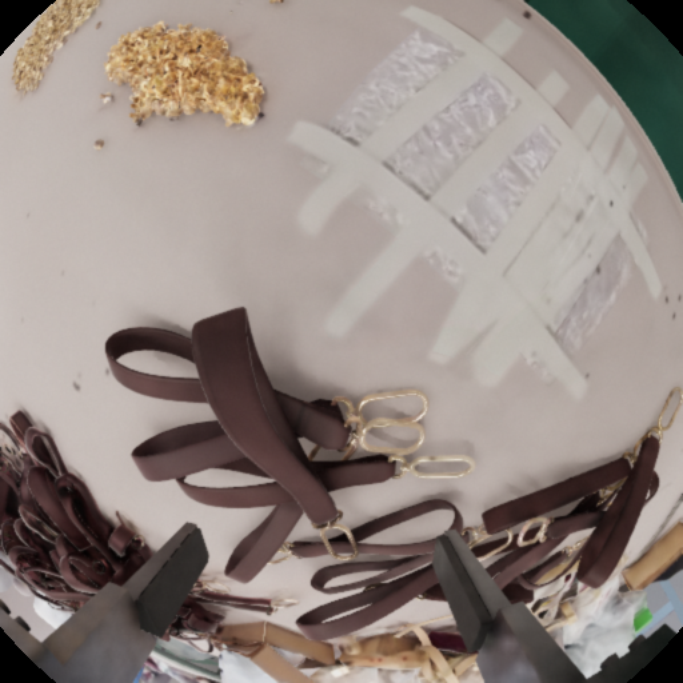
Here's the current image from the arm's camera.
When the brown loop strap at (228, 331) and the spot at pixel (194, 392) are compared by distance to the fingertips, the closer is the brown loop strap at (228, 331).
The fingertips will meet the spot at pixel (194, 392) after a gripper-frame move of 7.2cm to the left, 4.4cm up and 6.7cm forward.
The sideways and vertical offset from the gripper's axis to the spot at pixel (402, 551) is 5.2cm to the right and 7.8cm down.
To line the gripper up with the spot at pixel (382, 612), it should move 4.1cm to the right and 14.8cm down.
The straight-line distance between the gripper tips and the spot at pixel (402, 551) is 13.4cm.
